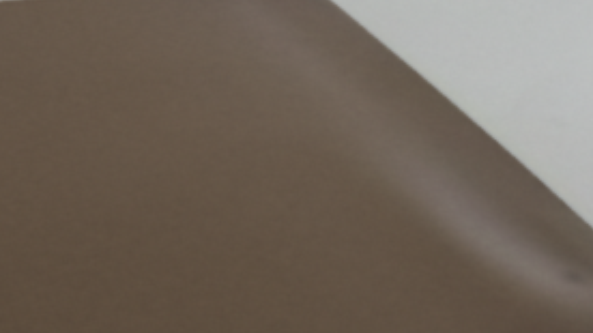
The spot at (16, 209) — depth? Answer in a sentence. From where the picture was taken, the spot at (16, 209) is about 0.678 m away.
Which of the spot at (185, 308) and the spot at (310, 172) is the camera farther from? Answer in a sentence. Measured from the camera, the farther of the spot at (185, 308) and the spot at (310, 172) is the spot at (310, 172).
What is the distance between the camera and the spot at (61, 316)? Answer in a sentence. The estimated depth of the spot at (61, 316) from the camera is 0.603 m.
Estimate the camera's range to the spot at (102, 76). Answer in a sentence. The spot at (102, 76) appears at a camera distance of 0.810 m.
